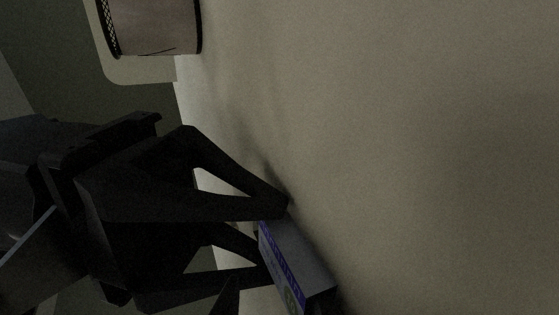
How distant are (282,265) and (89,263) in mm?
101

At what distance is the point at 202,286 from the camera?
0.444 ft

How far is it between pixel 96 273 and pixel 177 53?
0.24 m

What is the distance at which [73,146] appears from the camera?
111 mm

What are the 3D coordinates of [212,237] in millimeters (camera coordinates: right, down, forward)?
(-46, 54, 175)

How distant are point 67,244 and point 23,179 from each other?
0.124ft

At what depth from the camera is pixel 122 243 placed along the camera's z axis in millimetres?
124

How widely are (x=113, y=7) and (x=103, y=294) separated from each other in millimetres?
244

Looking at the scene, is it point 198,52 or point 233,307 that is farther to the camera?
point 198,52

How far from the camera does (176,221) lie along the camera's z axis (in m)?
0.11

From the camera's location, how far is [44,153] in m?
0.11

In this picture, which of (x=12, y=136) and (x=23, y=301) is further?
(x=12, y=136)

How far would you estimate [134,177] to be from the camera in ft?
0.35

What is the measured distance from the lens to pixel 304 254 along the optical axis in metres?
0.11

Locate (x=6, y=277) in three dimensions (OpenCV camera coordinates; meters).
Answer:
(-0.111, 0.049, 0.102)

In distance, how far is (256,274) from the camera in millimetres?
141

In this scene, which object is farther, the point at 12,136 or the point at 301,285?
the point at 12,136
